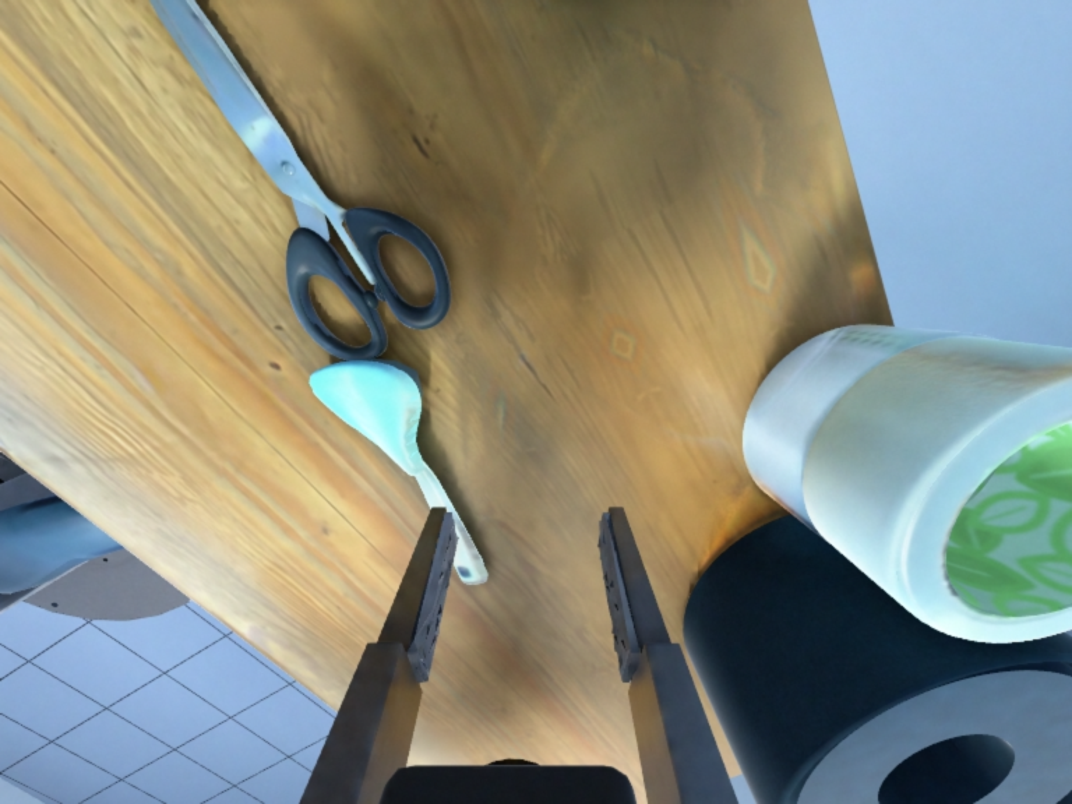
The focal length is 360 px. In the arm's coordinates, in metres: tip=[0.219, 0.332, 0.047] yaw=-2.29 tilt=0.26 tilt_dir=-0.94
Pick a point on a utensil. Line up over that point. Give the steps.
Utensil: pixel (377, 413)
Spot straight below the gripper: (522, 428)
Offset right in the image ≈ -0.064 m
Offset up in the image ≈ 0.018 m
Image right, in the arm's axes = (cos(yaw), sin(yaw)) = (cos(-2.29), sin(-2.29)) = (-0.659, -0.752)
Image up, in the arm's axes = (-sin(yaw), cos(yaw)) = (0.752, -0.659)
Move = offset right × image right + offset up × image up = -0.064 × (-0.659, -0.752) + 0.018 × (0.752, -0.659) = (0.056, 0.036) m
Goal = tip + move = (0.219, 0.332) + (0.056, 0.036) = (0.275, 0.368) m
Length of the move = √(0.056² + 0.036²) = 0.067 m
Lined up already (within 0.02 m)? 0.067 ≥ 0.02, so no
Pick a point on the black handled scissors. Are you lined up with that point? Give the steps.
Black handled scissors: pixel (313, 260)
Spot straight below the gripper: (522, 428)
Offset right in the image ≈ -0.087 m
Offset up in the image ≈ 0.082 m
Image right, in the arm's axes = (cos(yaw), sin(yaw)) = (cos(-2.29), sin(-2.29)) = (-0.659, -0.752)
Image up, in the arm's axes = (-sin(yaw), cos(yaw)) = (0.752, -0.659)
Move = offset right × image right + offset up × image up = -0.087 × (-0.659, -0.752) + 0.082 × (0.752, -0.659) = (0.119, 0.011) m
Goal = tip + move = (0.219, 0.332) + (0.119, 0.011) = (0.338, 0.343) m
Length of the move = √(0.119² + 0.011²) = 0.120 m
Lined up (within 0.02 m)? 0.120 ≥ 0.02, so no
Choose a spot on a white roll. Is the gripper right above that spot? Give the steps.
White roll: pixel (825, 360)
Spot straight below the gripper: (522, 428)
Offset right in the image ≈ 0.138 m
Offset up in the image ≈ 0.040 m
Image right, in the arm's axes = (cos(yaw), sin(yaw)) = (cos(-2.29), sin(-2.29)) = (-0.659, -0.752)
Image up, in the arm's axes = (-sin(yaw), cos(yaw)) = (0.752, -0.659)
Move = offset right × image right + offset up × image up = 0.138 × (-0.659, -0.752) + 0.040 × (0.752, -0.659) = (-0.061, -0.130) m
Goal = tip + move = (0.219, 0.332) + (-0.061, -0.130) = (0.158, 0.202) m
Length of the move = √((-0.061)² + (-0.130)²) = 0.144 m
Lined up (within 0.02 m)? 0.144 ≥ 0.02, so no
